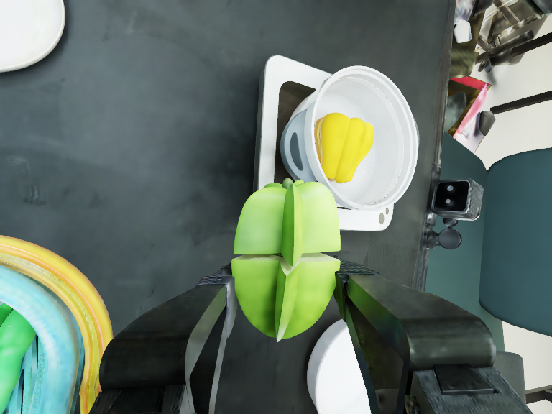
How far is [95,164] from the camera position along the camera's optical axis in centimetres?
22.6

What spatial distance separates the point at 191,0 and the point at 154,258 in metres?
0.228

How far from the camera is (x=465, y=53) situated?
0.867 m

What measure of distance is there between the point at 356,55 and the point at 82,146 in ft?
1.011

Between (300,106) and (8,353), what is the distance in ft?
0.830

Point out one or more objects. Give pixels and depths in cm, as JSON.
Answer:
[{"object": "green toy vegetable", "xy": [303, 224], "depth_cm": 12.4}]

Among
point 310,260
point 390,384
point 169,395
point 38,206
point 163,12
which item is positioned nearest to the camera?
point 169,395

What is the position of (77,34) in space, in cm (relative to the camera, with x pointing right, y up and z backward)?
(-14.9, 12.9, -22.2)

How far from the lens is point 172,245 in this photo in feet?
0.823

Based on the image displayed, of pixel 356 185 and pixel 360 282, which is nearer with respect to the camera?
pixel 360 282

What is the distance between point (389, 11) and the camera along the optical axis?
384mm

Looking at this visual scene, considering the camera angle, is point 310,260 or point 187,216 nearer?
point 310,260

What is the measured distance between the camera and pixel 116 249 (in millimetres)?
231

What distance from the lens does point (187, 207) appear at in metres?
0.257

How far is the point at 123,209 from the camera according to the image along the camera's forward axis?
0.234 m

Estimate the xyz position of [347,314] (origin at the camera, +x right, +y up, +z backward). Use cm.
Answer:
(3.0, -4.5, -12.5)

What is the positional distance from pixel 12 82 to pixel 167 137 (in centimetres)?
10.4

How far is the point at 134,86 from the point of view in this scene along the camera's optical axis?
0.785ft
